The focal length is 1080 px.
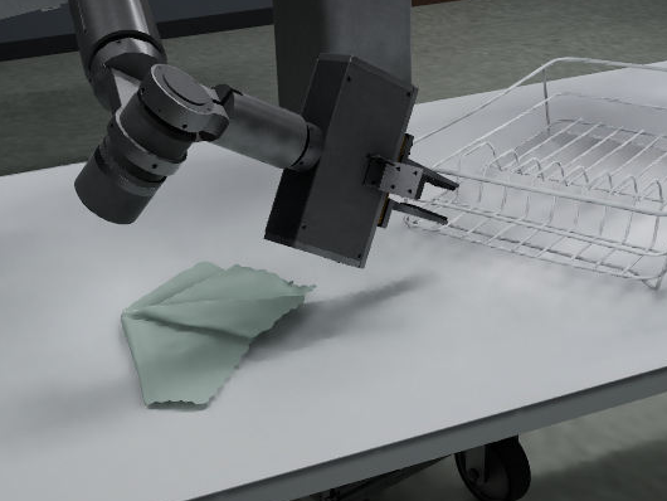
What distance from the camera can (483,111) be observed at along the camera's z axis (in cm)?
145.5

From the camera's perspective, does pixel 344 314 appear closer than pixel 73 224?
Yes

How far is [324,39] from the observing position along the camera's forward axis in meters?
1.47

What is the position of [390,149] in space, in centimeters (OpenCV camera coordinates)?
(4.9, -8.7, 92.7)

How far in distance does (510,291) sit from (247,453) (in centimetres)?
32.7

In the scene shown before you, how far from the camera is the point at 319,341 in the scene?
920 mm

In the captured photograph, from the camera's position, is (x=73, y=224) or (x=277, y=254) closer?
(x=277, y=254)

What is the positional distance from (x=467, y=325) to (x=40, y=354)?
369 millimetres

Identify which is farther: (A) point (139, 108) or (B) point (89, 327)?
(B) point (89, 327)

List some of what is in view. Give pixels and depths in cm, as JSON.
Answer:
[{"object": "white wire dish rack", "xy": [477, 178], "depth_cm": 100.0}, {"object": "light green cloth", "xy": [173, 358], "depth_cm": 88.9}]

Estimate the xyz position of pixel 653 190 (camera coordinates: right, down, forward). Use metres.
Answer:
(0.350, -0.065, 1.188)

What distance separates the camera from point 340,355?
2.946 ft

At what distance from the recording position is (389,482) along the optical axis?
5.074 ft

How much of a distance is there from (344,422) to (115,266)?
36.1cm

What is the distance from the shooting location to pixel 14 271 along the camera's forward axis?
106.6 cm

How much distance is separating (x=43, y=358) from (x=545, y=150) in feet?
2.23

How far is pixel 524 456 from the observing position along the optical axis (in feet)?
5.89

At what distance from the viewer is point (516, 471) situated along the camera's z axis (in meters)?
1.78
